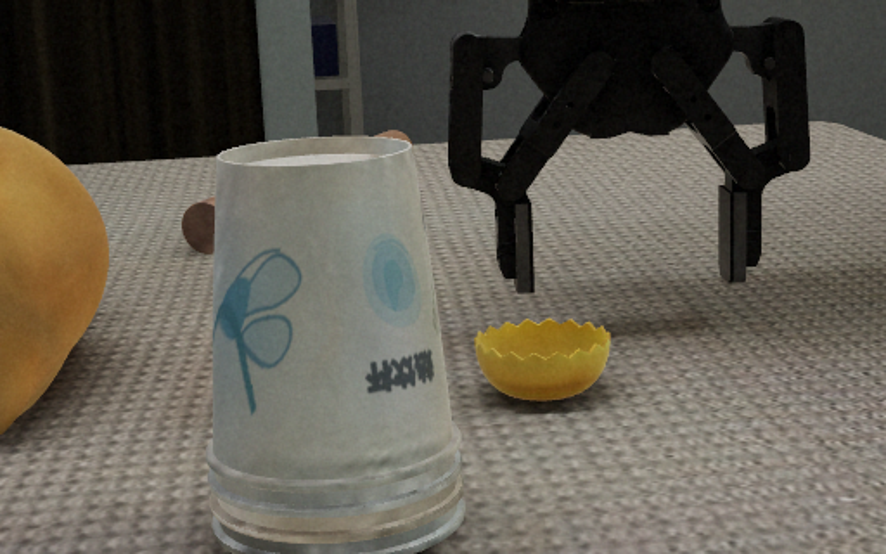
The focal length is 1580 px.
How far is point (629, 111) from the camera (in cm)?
62.0
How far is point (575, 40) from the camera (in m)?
0.613
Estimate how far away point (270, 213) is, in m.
0.408
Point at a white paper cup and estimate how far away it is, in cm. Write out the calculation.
Position in the image: (315, 376)
Endpoints: (213, 315), (437, 315)
Size in pixels = 437 − 213 = 224 px
Real size ≈ 6.1 cm
Depth = focal length × real size / size in pixels = 1580 × 6.1 / 224 = 43.0 cm
